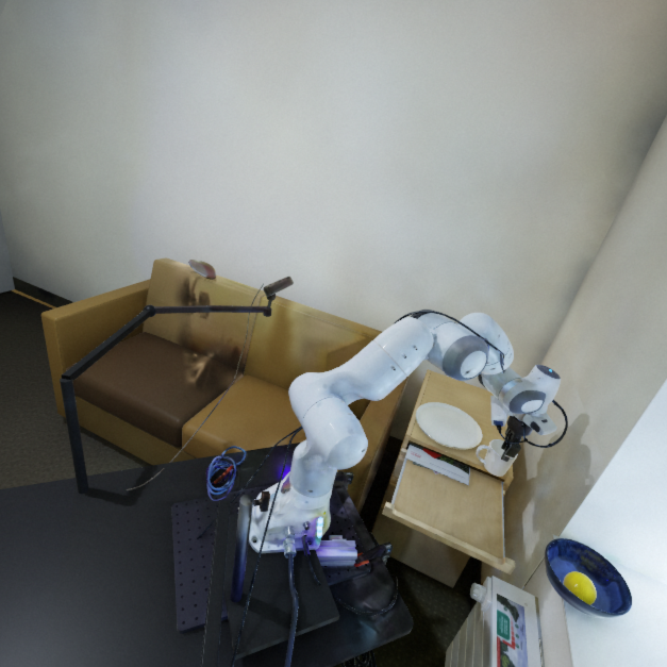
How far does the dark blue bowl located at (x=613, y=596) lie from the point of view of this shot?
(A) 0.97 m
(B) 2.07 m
(A)
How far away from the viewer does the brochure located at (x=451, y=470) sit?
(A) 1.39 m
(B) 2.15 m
(A)
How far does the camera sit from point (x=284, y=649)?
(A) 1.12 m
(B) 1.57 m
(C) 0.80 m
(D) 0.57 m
(C)
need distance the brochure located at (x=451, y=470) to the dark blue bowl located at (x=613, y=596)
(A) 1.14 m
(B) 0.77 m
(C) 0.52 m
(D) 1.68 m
(C)
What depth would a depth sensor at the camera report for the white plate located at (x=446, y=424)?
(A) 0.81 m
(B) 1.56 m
(B)
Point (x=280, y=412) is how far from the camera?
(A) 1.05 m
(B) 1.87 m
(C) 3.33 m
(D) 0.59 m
(B)
